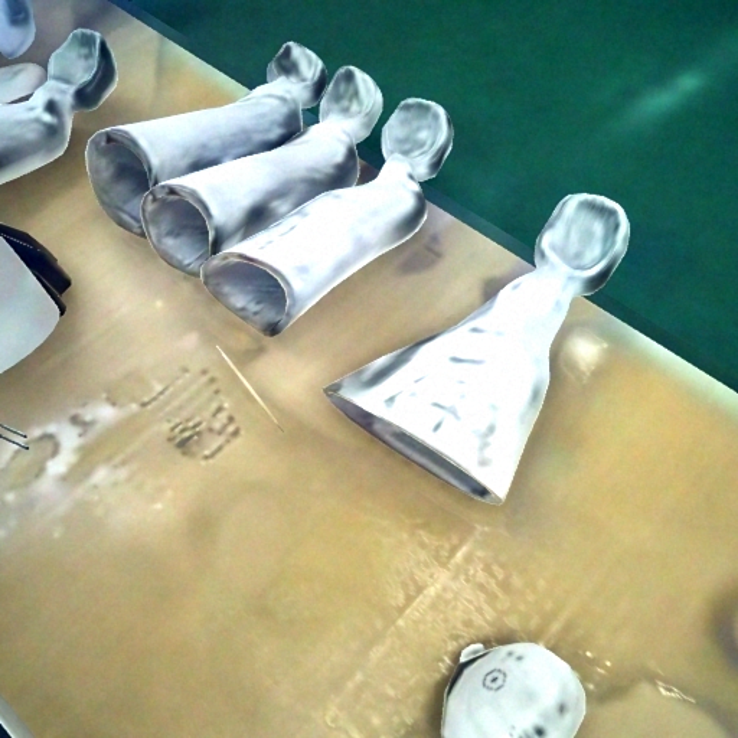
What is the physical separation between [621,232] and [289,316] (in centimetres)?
16.9

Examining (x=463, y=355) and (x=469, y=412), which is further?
(x=463, y=355)

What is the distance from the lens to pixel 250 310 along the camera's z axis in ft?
1.356

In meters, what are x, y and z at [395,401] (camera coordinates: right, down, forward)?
(0.012, 0.014, 0.338)

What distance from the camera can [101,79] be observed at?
1.562 ft

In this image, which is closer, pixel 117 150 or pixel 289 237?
pixel 289 237

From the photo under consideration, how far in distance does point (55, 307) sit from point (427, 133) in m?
0.230

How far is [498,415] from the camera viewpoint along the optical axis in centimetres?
33.6

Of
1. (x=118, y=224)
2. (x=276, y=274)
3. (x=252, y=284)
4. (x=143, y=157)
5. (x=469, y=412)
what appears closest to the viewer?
(x=469, y=412)

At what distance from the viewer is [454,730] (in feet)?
0.948

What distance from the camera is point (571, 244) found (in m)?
0.399

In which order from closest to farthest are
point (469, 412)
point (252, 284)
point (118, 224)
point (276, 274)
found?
point (469, 412) < point (276, 274) < point (252, 284) < point (118, 224)

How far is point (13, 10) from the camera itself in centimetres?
52.0

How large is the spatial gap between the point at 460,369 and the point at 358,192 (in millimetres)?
120

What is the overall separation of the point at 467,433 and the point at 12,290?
0.706ft

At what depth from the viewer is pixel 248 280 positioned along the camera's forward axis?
41.7 cm

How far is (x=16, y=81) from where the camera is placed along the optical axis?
52.2cm

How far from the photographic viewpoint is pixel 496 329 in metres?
0.365

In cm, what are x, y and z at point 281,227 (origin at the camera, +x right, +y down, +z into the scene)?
(-4.4, -7.1, 38.5)

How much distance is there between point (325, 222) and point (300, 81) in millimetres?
159

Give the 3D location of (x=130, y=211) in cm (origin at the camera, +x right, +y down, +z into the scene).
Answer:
(-13.9, -9.2, 44.8)

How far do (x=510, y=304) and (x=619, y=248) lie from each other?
0.061 metres

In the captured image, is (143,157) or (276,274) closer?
(276,274)
